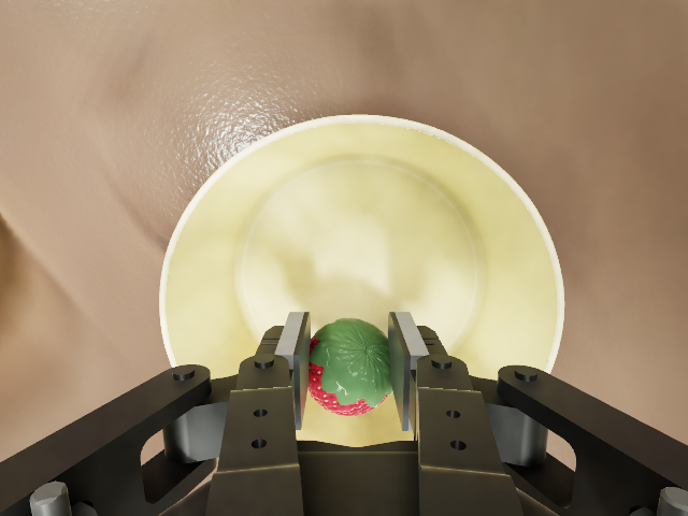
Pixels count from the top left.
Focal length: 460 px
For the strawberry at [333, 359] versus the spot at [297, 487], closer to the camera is the spot at [297, 487].
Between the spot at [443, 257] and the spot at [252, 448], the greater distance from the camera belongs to the spot at [443, 257].
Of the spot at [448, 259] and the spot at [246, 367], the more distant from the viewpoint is the spot at [448, 259].
